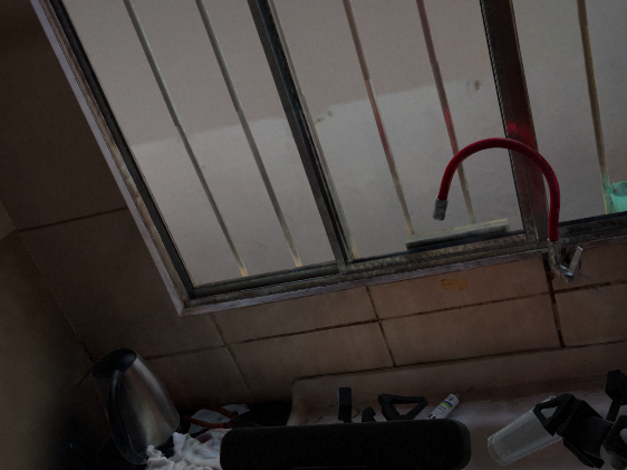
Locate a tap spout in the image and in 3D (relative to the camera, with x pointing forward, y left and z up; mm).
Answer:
(460, 156), at (1140, -251, 132)

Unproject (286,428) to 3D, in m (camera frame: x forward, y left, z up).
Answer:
(0.476, 0.018, -0.136)

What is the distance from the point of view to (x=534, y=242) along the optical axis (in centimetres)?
120.9

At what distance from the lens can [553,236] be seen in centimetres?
113.9

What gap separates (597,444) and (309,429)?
0.640 meters

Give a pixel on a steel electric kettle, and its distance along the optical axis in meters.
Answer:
[137,425], 1.399 meters

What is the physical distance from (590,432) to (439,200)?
1.547 feet

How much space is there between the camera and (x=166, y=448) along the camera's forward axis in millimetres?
1455

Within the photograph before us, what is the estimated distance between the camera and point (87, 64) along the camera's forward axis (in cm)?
129.9

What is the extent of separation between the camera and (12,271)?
4.675 feet

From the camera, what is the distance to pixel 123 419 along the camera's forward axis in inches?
52.52

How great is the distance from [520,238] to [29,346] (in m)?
0.989

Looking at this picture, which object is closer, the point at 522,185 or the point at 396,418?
the point at 396,418

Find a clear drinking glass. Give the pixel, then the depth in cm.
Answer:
(519, 438), 106.3 cm

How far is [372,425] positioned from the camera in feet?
1.471

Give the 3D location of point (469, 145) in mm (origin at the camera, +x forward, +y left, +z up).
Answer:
(1128, -264, 150)

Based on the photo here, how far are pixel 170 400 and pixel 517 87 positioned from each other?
937mm

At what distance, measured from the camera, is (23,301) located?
143.6 cm
